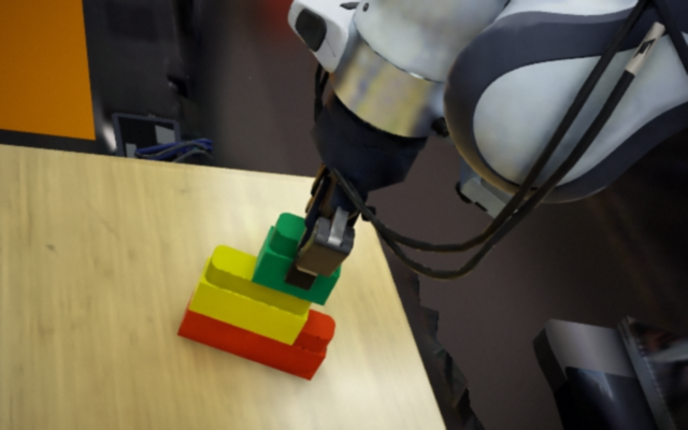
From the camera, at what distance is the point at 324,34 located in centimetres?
56.6

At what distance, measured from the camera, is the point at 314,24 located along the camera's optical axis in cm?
57.4

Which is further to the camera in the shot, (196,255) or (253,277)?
(196,255)

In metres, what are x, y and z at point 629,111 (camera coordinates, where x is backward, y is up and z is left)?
(-0.399, 0.048, -0.133)

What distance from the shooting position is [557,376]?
2.937 feet

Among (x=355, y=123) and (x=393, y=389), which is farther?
(x=393, y=389)

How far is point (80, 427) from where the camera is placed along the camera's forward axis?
2.166 ft

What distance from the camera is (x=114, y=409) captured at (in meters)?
0.682

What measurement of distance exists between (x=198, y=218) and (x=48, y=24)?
1.576 meters

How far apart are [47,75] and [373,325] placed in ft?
4.960

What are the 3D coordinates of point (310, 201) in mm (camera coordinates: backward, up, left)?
(-677, 11, 27)

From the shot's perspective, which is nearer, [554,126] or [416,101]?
[554,126]

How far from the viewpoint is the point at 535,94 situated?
1.327ft

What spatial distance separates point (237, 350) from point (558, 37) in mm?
454

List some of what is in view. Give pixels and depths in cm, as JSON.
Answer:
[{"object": "yellow block", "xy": [282, 320], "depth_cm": 72.5}, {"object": "red block", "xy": [216, 333], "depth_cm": 74.5}]

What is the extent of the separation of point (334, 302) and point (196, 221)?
15.9cm

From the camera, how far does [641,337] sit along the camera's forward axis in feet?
3.106

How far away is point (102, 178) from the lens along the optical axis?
0.846 metres
